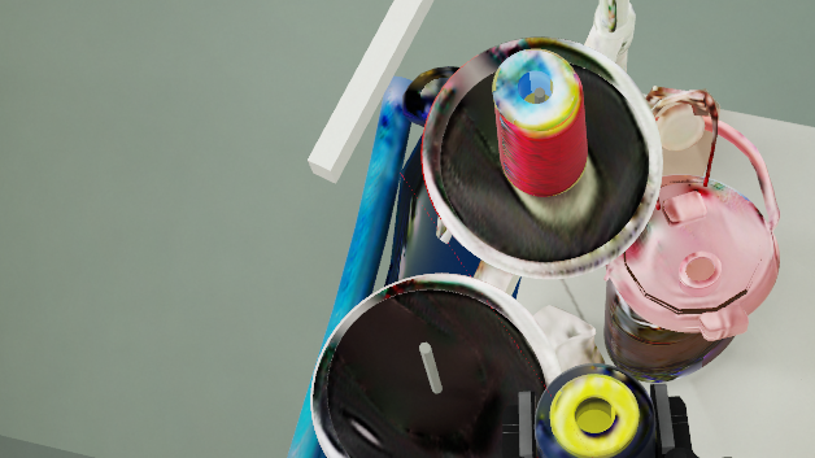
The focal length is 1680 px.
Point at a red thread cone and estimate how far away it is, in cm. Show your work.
Location: (541, 168)
Edge pixels: (497, 127), (585, 117)
Size in the image = √((585 - 497)² + (127 - 117)²) = 89 px
Actual size ≈ 4.2 cm
Depth = focal length · actual size / size in the image = 1680 · 4.2 / 89 = 79.3 cm
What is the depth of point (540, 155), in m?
0.808
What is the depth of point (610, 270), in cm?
97.6
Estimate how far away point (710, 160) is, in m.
0.972
